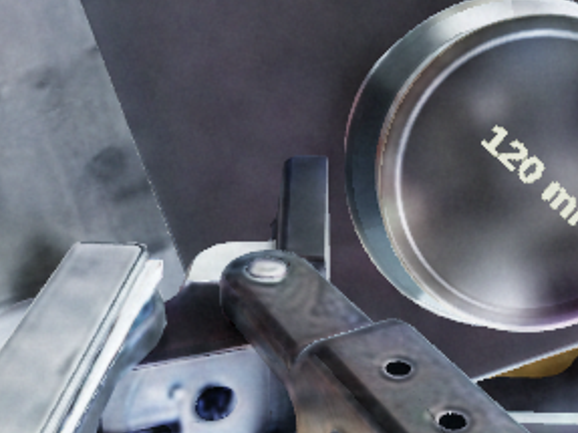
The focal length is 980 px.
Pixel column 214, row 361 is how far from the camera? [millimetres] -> Looks like 118 millimetres.
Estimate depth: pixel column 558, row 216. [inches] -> That's 5.9 inches.
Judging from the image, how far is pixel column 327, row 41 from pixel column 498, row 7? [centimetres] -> Roughly 6.1 centimetres in a straight line.
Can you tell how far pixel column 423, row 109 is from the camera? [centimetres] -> The camera is 14.9 centimetres from pixel column 423, row 109.
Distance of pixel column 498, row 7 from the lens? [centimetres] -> Roughly 16.8 centimetres from the viewpoint.
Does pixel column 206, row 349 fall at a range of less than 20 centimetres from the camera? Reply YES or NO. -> YES
